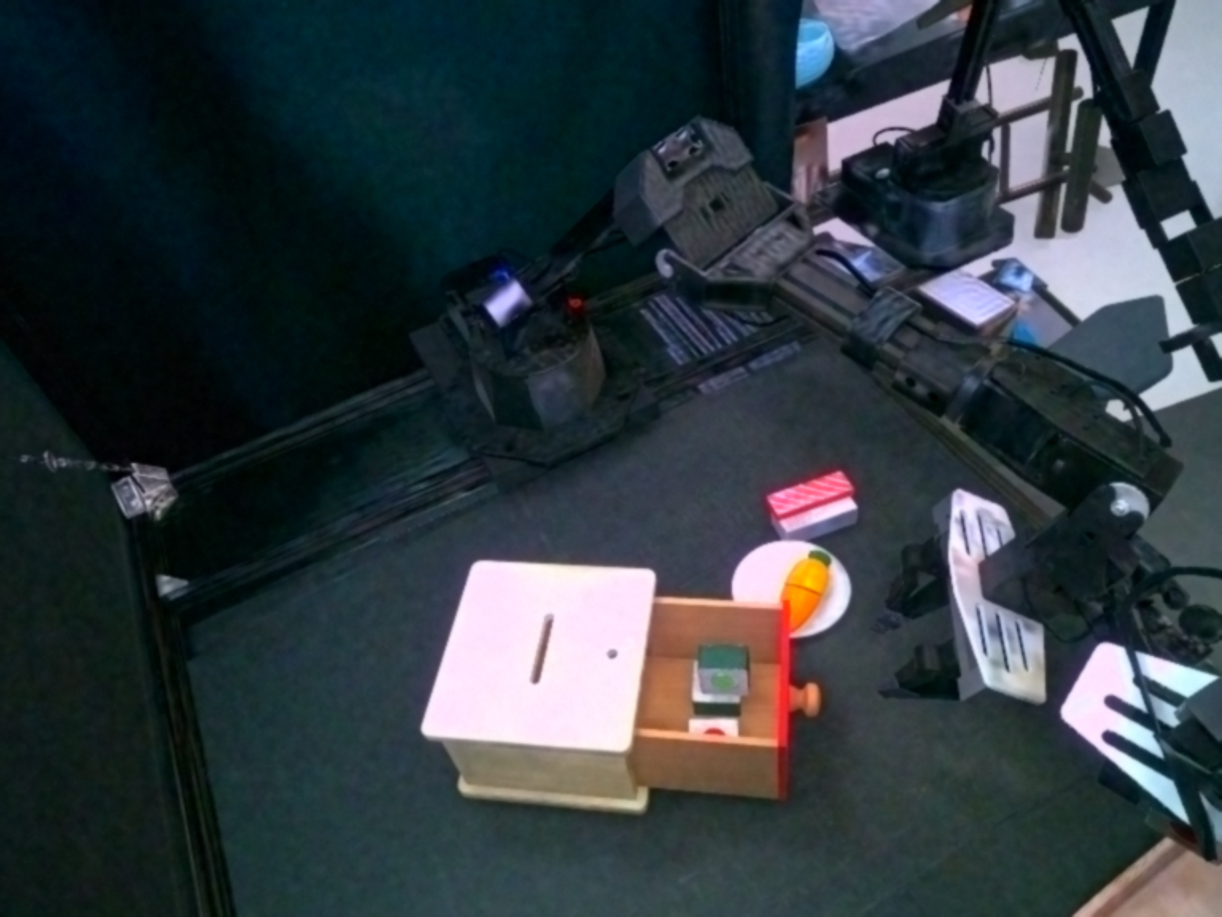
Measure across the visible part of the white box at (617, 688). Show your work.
Actual span ≈ 27.8 cm
Edges: (439, 671), (819, 709)
Span in the image = √((819 - 439)² + (709 - 671)²) = 382 px
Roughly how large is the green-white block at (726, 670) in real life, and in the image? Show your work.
Actual span ≈ 3.9 cm
Edges: (696, 670), (749, 670)
Span in the image = 749 - 696 = 53 px
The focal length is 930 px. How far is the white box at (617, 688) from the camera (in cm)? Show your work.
Depth = focal length · actual span / span in the image = 930 · 27.8 / 382 = 67.7 cm
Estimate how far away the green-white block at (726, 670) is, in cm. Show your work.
Depth = focal length · actual span / span in the image = 930 · 3.9 / 53 = 68.4 cm
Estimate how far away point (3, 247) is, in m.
0.797
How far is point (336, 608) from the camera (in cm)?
87.1
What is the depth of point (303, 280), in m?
0.959
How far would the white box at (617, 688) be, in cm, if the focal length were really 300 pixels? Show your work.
Depth = focal length · actual span / span in the image = 300 · 27.8 / 382 = 21.8 cm
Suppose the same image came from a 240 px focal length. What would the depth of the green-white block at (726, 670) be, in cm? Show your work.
Depth = focal length · actual span / span in the image = 240 · 3.9 / 53 = 17.7 cm
